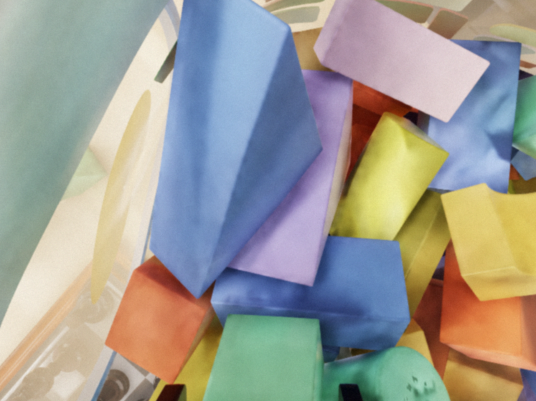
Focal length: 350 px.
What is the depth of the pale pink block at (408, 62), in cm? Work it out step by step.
True span ~ 6.6 cm
Edges: (325, 21), (469, 92)
Apparent span = sqrt((469 - 325)**2 + (92 - 21)**2) = 161 px
Distance from the camera = focal length * true span / apparent span = 350 * 6.6 / 161 = 14.3 cm
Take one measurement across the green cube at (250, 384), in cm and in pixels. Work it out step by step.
True span ~ 4.4 cm
Edges: (208, 382), (322, 389)
Apparent span = sqrt((322 - 208)**2 + (389 - 382)**2) = 114 px
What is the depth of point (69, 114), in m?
0.078
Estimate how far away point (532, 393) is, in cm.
19.0
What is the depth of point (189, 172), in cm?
10.7
